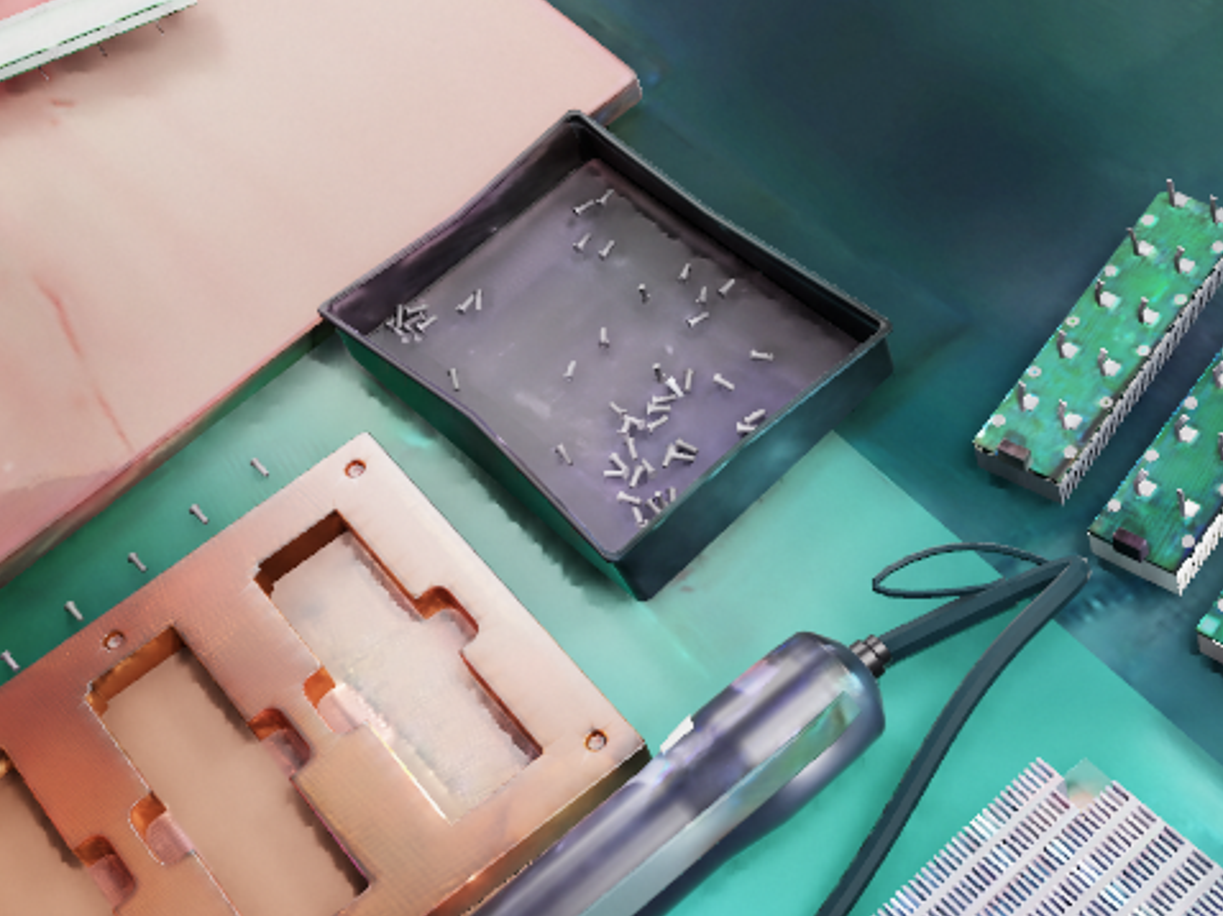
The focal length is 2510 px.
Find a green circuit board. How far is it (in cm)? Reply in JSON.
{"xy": [1124, 333], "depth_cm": 111.5}
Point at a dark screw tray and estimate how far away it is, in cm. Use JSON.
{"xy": [561, 310], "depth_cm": 120.0}
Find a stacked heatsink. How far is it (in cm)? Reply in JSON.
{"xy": [947, 914], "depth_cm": 93.3}
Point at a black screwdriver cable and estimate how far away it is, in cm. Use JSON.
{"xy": [935, 628], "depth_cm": 102.1}
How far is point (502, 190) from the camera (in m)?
1.215
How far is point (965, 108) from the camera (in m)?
1.241
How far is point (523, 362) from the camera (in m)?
1.185
